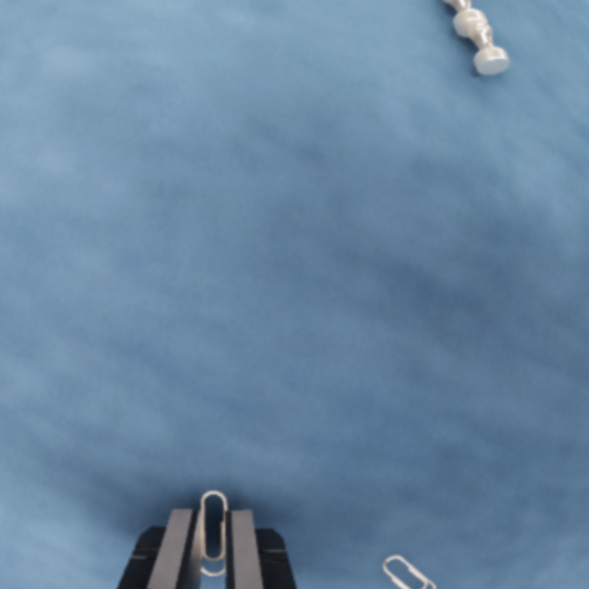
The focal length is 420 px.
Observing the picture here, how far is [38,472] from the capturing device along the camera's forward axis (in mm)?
93

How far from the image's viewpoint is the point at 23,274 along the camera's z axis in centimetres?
9.4

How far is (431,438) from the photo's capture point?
0.111m

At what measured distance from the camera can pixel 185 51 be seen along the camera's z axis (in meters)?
0.102

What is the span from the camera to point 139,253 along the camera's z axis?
0.099 m

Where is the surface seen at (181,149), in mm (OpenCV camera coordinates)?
(-29, -38, 101)

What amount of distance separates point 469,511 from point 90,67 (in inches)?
6.95

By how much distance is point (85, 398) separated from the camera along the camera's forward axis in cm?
9.6

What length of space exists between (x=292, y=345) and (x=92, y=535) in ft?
0.261

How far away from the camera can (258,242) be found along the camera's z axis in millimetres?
104

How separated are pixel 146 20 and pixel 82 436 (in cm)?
12.1

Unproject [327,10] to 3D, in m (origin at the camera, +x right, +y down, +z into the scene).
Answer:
(0.013, -0.087, 0.109)

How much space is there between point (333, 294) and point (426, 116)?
0.061m

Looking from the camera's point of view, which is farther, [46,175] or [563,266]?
[563,266]

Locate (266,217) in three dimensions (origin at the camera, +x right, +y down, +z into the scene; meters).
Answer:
(-0.007, -0.019, 0.104)

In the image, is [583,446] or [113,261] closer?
[113,261]

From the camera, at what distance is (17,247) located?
9.3cm

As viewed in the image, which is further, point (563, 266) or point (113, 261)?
point (563, 266)

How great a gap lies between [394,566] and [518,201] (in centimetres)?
11.8

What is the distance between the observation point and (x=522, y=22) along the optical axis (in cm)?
12.2

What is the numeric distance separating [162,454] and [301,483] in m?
0.038
